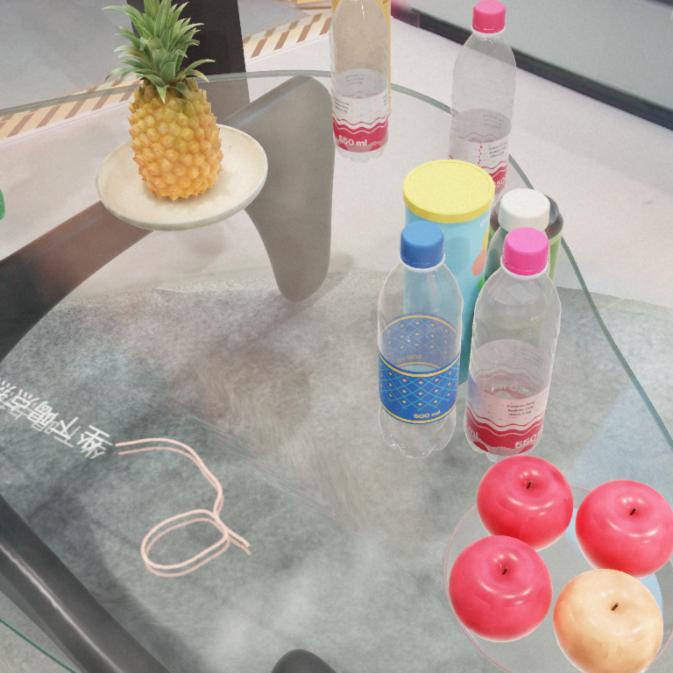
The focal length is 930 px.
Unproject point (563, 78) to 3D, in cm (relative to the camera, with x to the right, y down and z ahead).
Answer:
(47.2, -53.6, 193.8)

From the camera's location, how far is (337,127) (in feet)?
3.484

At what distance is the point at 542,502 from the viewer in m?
0.665

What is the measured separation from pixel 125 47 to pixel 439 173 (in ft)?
1.281

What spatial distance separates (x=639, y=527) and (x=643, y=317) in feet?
2.813

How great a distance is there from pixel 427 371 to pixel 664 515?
0.195 metres

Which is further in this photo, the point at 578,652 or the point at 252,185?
the point at 252,185

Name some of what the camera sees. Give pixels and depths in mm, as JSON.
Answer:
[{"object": "water bottle", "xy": [356, 76], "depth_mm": 1002}, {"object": "yellow-orange apple", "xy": [614, 629], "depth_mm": 595}, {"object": "orange pineapple", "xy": [174, 140], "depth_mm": 986}, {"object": "empty bottle", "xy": [405, 396], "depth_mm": 721}]

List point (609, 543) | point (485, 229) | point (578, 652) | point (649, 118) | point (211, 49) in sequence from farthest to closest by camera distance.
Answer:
point (649, 118) > point (211, 49) > point (485, 229) > point (609, 543) > point (578, 652)

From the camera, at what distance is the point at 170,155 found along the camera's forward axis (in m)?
0.990

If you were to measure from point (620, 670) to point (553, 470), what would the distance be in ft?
0.482

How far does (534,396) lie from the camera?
71.2cm

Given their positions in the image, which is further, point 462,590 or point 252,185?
point 252,185

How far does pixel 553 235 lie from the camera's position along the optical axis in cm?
82.4

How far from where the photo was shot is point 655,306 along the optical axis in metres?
1.463

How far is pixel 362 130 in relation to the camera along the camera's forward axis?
41.28 inches

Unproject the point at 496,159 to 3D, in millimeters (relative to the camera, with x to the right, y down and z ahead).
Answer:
(166, -183, 969)

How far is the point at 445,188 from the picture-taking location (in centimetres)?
72.1
